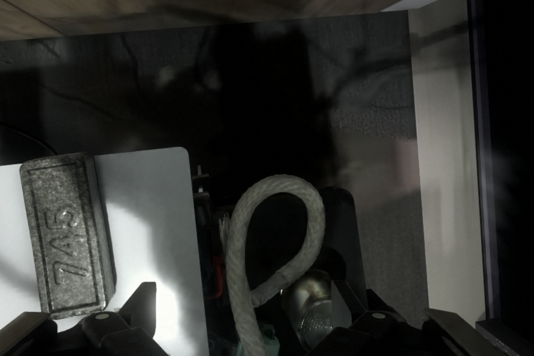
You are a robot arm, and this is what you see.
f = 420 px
depth of the grey rectangular block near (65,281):
0.327 meters
point (132,214) separation from fingertips:
0.198 meters
tip-to-point (60,167) offset:
Left 0.147 meters, up 0.052 meters, forward 0.136 meters
the grey rectangular block left-right offset from the gripper axis:
Left 0.143 meters
